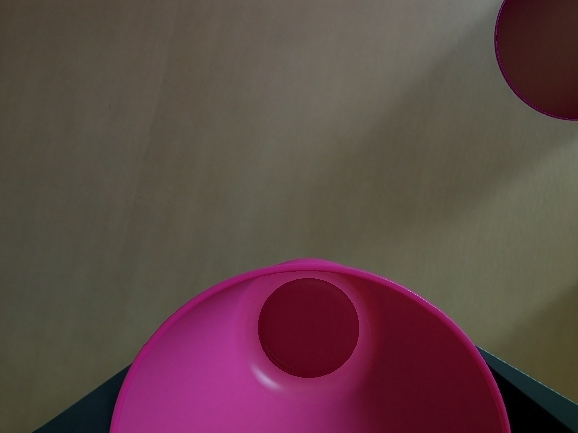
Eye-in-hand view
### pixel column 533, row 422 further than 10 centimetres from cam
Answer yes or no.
No.

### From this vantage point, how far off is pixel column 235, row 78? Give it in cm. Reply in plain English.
Around 20.6 centimetres.

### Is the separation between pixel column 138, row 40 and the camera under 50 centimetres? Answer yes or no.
Yes.

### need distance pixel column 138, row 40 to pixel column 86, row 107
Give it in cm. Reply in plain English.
Straight line: 4.0 centimetres.

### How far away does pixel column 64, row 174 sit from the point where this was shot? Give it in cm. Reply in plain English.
20.8 centimetres or so.

